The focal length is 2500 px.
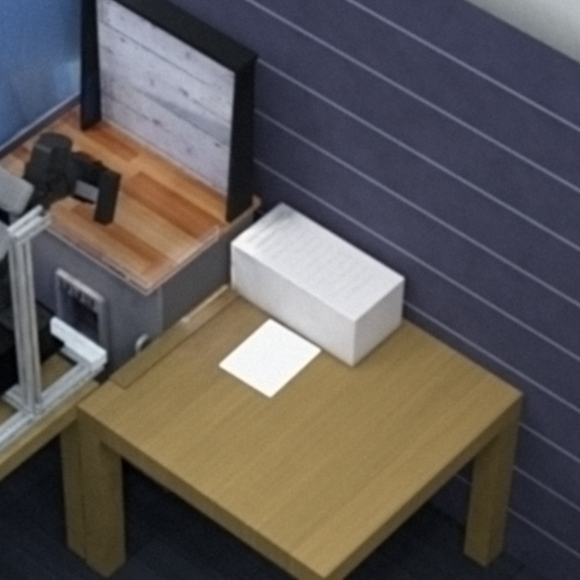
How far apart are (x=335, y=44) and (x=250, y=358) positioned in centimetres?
58.9

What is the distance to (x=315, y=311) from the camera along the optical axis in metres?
4.328

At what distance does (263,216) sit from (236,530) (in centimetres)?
60.5

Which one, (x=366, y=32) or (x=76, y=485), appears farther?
(x=76, y=485)

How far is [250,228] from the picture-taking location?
14.464 feet

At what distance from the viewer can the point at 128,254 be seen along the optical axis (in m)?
4.325

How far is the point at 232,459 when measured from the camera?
420.0 cm

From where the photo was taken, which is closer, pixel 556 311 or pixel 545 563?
pixel 556 311

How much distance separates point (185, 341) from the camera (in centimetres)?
438.4

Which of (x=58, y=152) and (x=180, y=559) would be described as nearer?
(x=58, y=152)

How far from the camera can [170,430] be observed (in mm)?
4241

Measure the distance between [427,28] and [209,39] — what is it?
420 mm

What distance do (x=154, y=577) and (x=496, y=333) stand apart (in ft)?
2.666

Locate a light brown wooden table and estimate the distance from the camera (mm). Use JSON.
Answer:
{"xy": [141, 359], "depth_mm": 4343}

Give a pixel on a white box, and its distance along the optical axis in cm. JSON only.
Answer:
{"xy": [280, 249], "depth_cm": 437.4}

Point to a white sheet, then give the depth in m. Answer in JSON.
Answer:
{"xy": [269, 364], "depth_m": 4.348}

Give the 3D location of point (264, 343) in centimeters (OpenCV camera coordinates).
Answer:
(-4.4, 9.4, 438.1)

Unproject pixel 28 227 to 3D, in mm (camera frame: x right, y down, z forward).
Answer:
(-410, -98, 3905)

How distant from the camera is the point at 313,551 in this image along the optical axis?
4.068m

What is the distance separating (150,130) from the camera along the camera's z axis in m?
4.474
